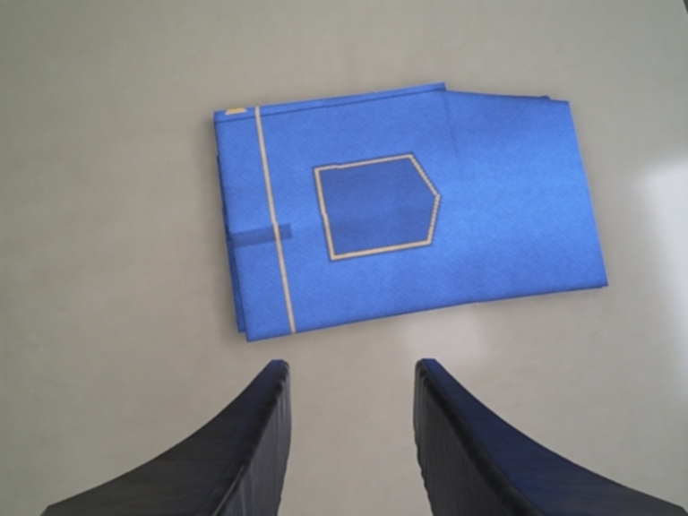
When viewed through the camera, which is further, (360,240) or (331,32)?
(331,32)

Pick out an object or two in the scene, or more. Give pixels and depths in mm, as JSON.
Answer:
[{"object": "blue trousers", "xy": [447, 215], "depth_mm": 295}]

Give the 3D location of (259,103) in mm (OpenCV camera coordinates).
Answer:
(-62, -112, 323)

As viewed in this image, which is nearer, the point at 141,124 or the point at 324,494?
the point at 324,494

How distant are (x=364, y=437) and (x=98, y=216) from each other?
236 millimetres

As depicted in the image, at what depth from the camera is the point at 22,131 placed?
0.32m

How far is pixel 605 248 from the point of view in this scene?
1.027ft

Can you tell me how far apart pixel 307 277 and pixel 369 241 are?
47 millimetres

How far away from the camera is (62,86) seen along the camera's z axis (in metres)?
0.32

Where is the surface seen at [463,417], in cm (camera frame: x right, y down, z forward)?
(2.3, 3.0, 8.5)

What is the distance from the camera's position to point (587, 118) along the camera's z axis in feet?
1.07

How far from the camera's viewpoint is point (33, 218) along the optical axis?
308mm

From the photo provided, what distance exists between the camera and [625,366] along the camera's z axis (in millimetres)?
302

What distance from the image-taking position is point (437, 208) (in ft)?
0.97

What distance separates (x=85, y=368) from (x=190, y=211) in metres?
0.12

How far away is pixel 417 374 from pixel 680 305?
293 millimetres

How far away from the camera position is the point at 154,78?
1.062 ft

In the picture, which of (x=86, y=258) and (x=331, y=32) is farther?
(x=331, y=32)
